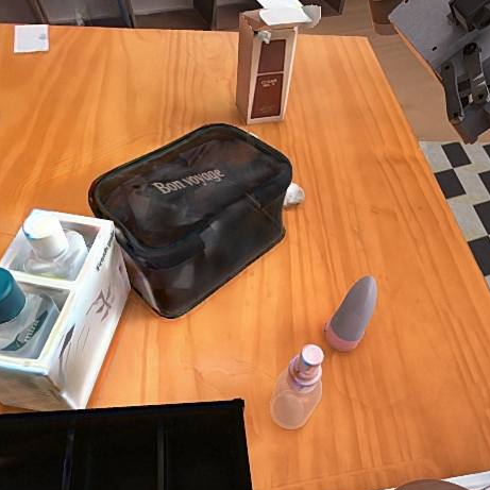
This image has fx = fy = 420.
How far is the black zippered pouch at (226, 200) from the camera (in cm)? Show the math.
Actual size ≈ 17.0 cm
Edge pixels: (122, 255), (292, 166)
Size in the image = sqrt((292 - 122)^2 + (255 - 166)^2) = 192 px
Distance = focal length * actual size / size in the image = 420 * 17.0 / 192 = 37.2 cm
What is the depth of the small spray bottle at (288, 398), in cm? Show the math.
Actual size ≈ 3.1 cm
Edge pixels: (273, 393), (314, 408)
Size in the image = sqrt((314 - 273)^2 + (408 - 393)^2) = 44 px
Distance = focal length * actual size / size in the image = 420 * 3.1 / 44 = 29.6 cm
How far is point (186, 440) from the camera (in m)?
0.18
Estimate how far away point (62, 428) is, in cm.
14.3
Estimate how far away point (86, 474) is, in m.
0.16
